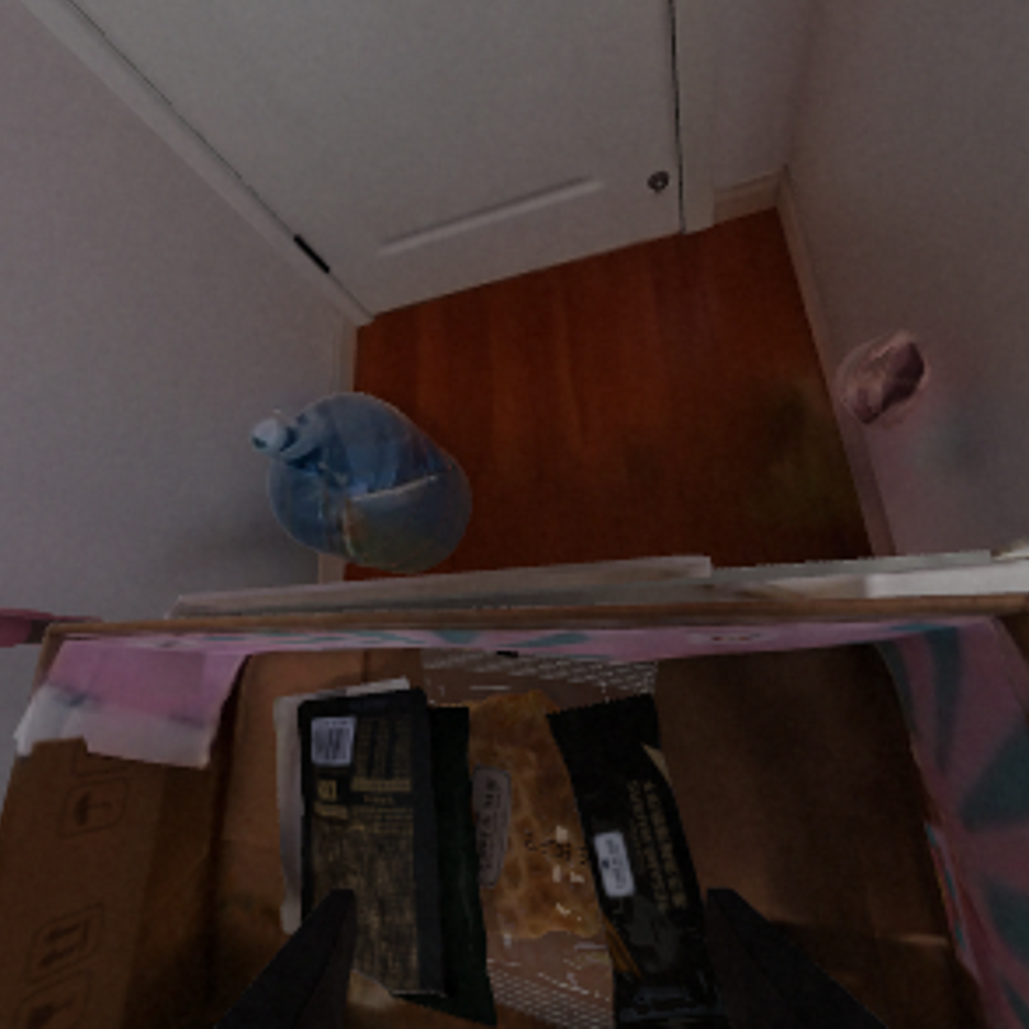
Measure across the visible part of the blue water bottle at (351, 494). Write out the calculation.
Real size ≈ 26.4 cm
Edge pixels: (331, 556), (383, 402)
Size in pixels = √((383 − 331)² + (556 − 402)²) = 163 px
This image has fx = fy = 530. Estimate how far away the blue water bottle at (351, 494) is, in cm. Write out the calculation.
Depth = focal length × real size / size in pixels = 530 × 26.4 / 163 = 85.8 cm
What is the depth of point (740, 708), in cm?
20.9
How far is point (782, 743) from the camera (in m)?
0.201
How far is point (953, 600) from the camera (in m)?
0.116
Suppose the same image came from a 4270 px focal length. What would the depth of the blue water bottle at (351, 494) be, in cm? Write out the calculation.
Depth = focal length × real size / size in pixels = 4270 × 26.4 / 163 = 691.6 cm
